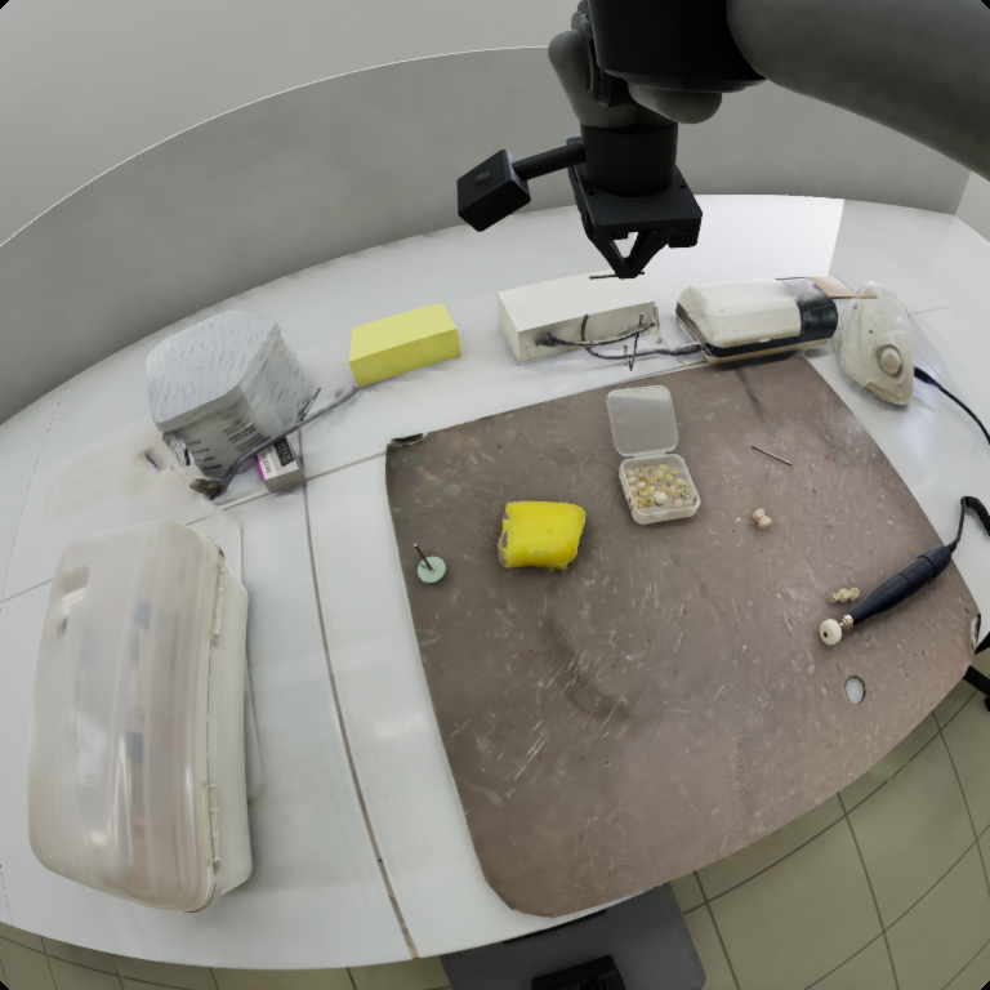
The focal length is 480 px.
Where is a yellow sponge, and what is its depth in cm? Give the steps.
Location: (535, 538)
Endpoints: (501, 532), (578, 539)
Apparent size = √((578 - 501)² + (539 - 532)²) = 77 px
Real size ≈ 5.9 cm
Depth = focal length · real size / apparent size = 480 · 5.9 / 77 = 36.8 cm
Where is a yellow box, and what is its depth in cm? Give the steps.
Location: (410, 333)
Endpoints: (349, 359), (456, 326)
Apparent size = √((456 - 349)² + (359 - 326)²) = 112 px
Real size ≈ 11.9 cm
Depth = focal length · real size / apparent size = 480 · 11.9 / 112 = 51.0 cm
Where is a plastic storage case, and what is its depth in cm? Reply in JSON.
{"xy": [121, 768], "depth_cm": 18.6}
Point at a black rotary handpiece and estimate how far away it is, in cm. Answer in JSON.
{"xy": [936, 566], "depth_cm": 30.0}
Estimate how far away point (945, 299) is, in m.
0.592
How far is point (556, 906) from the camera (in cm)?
23.1
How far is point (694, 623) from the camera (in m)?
0.334
